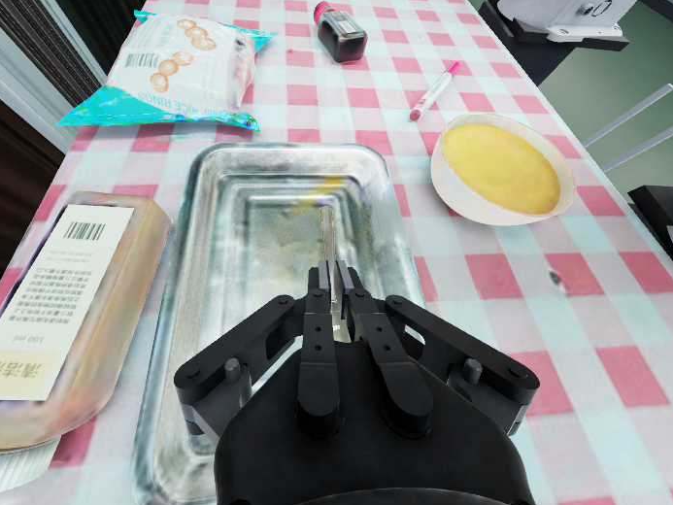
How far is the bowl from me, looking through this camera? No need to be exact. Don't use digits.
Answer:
Eight inches
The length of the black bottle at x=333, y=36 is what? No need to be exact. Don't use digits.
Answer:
Three inches
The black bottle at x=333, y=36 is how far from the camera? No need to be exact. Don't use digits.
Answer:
Twelve inches
